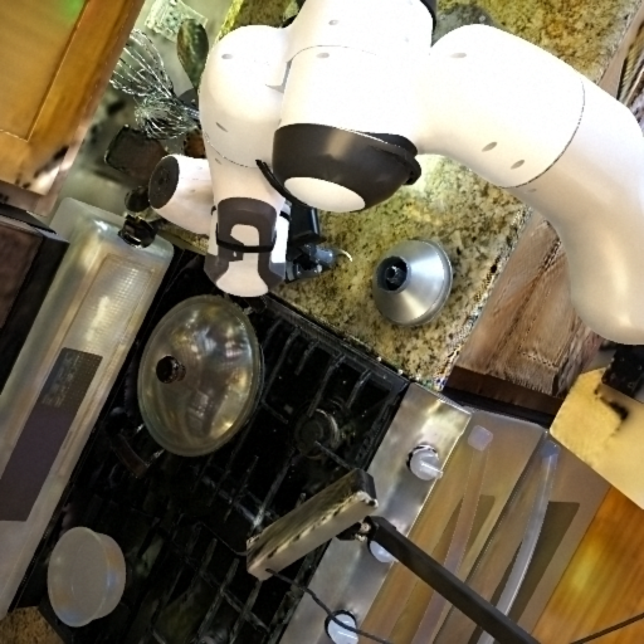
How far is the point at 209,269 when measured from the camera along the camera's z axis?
1058mm

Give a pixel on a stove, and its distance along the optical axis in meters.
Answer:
[278, 311], 1.483 meters

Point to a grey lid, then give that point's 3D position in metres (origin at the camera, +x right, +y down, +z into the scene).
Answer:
[413,296], at (0.134, -0.038, 1.287)

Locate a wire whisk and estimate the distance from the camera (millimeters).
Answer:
[195,112], 1481 millimeters

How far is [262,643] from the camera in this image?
4.503 ft

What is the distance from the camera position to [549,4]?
131.7 centimetres

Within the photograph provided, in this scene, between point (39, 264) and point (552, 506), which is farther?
point (552, 506)

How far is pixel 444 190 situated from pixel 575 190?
663mm

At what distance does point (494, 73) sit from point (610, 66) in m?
0.76

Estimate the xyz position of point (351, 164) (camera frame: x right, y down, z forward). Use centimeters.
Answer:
(2.2, -12.0, 66.6)

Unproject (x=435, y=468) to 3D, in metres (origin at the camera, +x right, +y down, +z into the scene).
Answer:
(0.164, 0.212, 1.268)

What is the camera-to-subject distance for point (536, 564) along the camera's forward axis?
1826 mm

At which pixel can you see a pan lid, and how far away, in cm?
[211,359], 140.7 cm

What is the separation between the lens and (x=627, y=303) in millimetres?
783

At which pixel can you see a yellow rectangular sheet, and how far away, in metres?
(596,421), 1.185 metres

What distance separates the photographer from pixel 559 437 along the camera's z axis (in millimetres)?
1212

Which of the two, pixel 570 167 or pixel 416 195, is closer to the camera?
pixel 570 167

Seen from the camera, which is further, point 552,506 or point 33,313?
point 552,506

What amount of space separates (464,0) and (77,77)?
0.66 metres

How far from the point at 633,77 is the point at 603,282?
723mm

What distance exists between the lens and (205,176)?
1.07 metres

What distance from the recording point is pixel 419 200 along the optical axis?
138.7 centimetres
